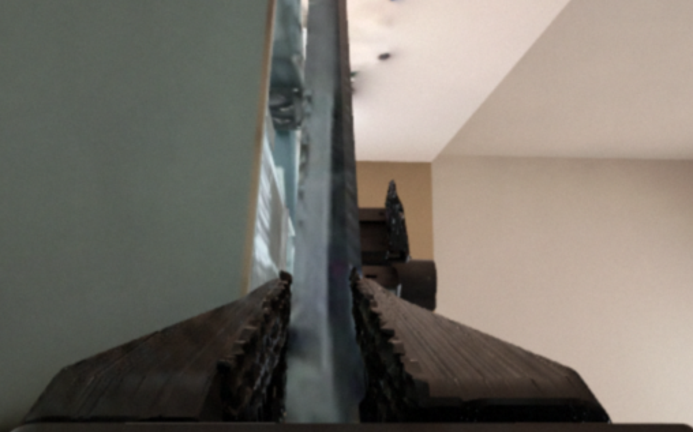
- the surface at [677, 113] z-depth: 143 centimetres.
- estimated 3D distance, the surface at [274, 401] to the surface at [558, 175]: 198 centimetres.
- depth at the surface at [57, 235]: 15 centimetres.
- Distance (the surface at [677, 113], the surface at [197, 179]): 167 centimetres.
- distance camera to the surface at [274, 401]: 10 centimetres.
